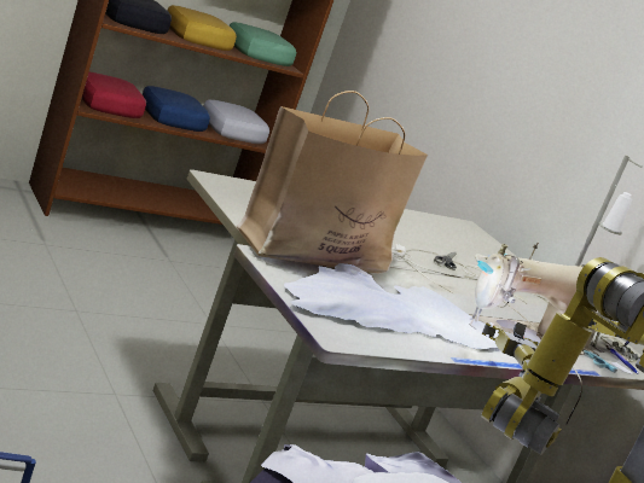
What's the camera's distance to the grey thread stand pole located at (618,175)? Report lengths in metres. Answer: 3.29 m
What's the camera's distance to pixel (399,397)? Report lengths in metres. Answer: 3.06 m
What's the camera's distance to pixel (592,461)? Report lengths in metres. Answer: 3.50 m
